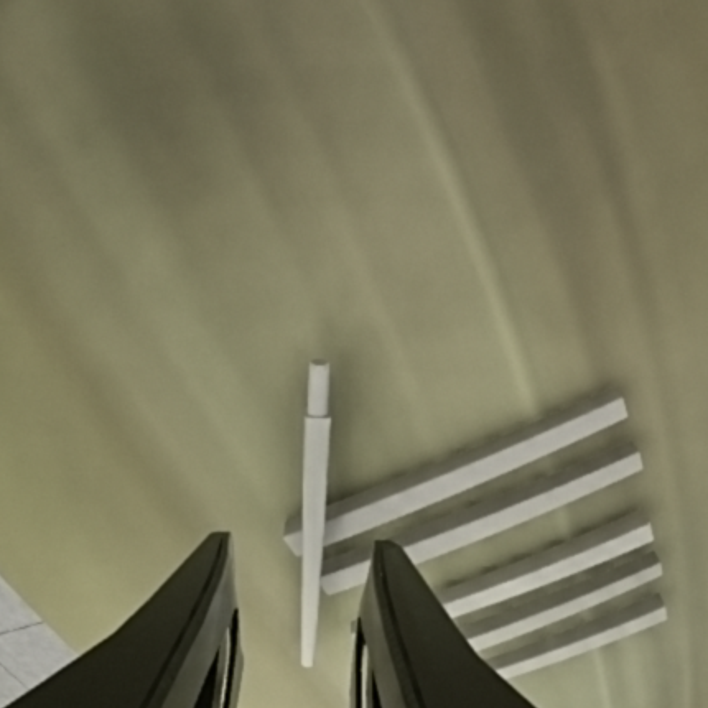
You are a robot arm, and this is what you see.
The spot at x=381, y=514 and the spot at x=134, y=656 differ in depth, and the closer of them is the spot at x=134, y=656.
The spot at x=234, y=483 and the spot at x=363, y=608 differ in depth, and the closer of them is the spot at x=363, y=608.
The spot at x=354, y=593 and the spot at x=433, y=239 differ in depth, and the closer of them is the spot at x=433, y=239.
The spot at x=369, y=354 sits 5 in from the camera.
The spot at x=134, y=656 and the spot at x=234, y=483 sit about 4 in from each other.
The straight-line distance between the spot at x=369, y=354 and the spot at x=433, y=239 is 1 in.
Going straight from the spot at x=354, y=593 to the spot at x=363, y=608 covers 3 in.
